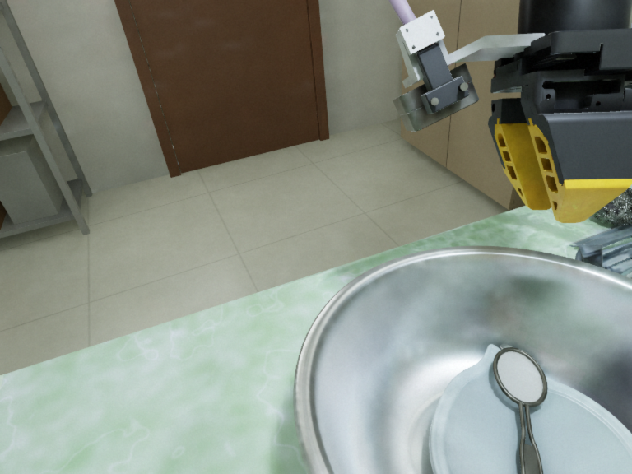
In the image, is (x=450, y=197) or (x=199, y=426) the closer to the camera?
(x=199, y=426)

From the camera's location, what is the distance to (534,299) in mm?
336

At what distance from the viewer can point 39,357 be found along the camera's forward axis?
1490mm

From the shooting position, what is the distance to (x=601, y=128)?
223mm

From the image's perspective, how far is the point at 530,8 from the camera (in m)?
0.24

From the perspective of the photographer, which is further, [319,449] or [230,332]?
[230,332]

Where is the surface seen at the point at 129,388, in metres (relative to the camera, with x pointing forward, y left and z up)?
(0.369, 0.156, -0.126)

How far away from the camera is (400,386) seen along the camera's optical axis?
33.8 cm

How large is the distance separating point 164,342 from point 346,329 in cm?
18.9

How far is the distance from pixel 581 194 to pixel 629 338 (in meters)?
0.13

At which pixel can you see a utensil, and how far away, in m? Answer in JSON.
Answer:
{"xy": [524, 372], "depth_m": 0.311}

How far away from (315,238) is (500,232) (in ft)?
4.67

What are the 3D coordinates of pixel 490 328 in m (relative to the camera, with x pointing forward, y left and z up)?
(0.352, -0.139, -0.073)

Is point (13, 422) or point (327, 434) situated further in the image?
point (13, 422)

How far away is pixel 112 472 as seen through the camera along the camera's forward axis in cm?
31.1

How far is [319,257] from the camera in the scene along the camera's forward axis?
179.3 centimetres

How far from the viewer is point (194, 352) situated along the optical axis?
393 mm

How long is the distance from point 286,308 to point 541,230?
0.29 metres
